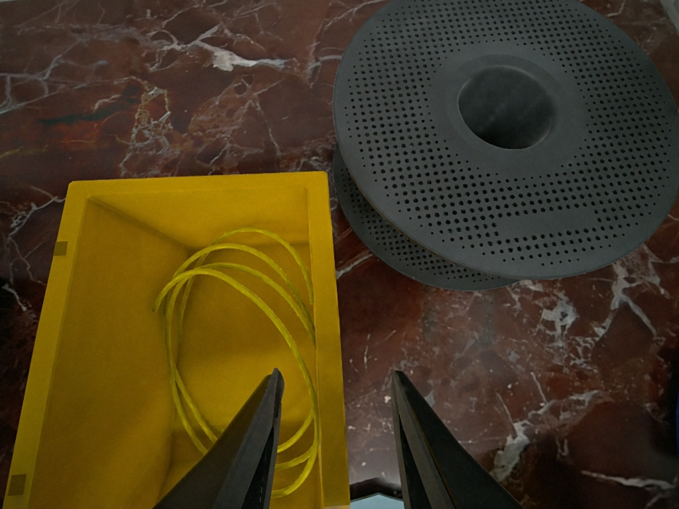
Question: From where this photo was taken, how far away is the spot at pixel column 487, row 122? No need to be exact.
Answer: ~20 centimeters

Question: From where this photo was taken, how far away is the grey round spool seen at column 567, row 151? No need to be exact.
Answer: ~14 centimeters

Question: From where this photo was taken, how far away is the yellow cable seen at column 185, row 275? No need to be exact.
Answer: ~14 centimeters

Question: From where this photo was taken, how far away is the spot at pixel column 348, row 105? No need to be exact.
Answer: ~15 centimeters

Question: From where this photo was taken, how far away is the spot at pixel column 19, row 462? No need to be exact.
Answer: ~10 centimeters

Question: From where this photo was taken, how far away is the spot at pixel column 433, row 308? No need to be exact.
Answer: ~19 centimeters

